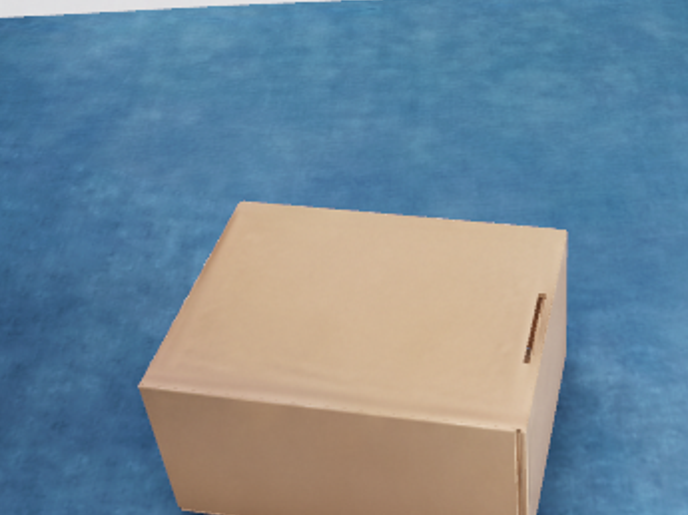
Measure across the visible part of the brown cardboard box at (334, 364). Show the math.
Actual span: about 12.1 cm
Endpoints: (162, 341), (558, 395)
Span in the image = sqrt((558 - 162)^2 + (395 - 341)^2) = 400 px
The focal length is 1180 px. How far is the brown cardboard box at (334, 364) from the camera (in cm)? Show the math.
Depth = focal length * actual span / span in the image = 1180 * 12.1 / 400 = 35.7 cm
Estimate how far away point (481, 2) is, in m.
0.63
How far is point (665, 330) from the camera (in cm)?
43.4
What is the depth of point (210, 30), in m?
0.62
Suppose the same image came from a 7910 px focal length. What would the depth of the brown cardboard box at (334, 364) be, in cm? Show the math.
Depth = focal length * actual span / span in the image = 7910 * 12.1 / 400 = 239.3 cm
